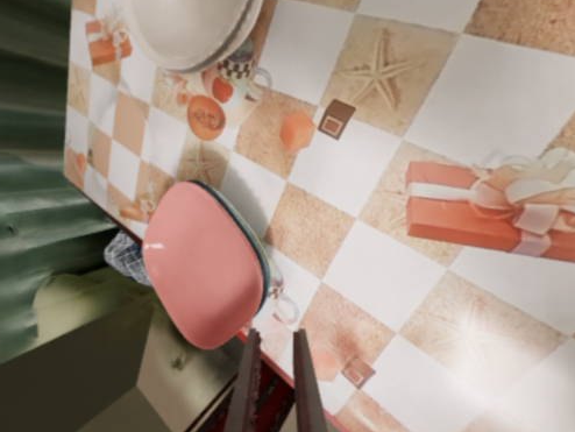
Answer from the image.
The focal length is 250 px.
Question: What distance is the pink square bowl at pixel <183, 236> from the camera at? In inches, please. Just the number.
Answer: 10.7

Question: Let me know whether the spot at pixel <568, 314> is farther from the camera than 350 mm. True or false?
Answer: False.

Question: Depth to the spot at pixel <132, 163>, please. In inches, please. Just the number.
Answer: 12.5

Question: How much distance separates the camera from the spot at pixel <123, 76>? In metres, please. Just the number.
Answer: 0.294

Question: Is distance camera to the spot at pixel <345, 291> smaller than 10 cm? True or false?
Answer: False.

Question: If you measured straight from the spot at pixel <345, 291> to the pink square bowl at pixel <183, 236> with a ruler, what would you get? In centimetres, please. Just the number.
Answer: 18.1

